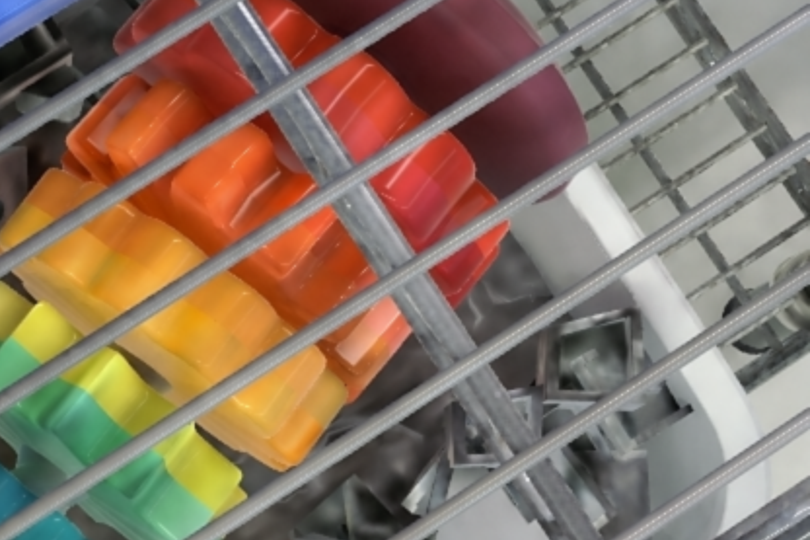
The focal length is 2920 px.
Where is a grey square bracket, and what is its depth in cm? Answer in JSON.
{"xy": [561, 347], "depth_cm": 97.7}
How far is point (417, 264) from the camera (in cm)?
53.1
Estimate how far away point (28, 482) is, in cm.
90.7
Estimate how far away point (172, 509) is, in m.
0.891
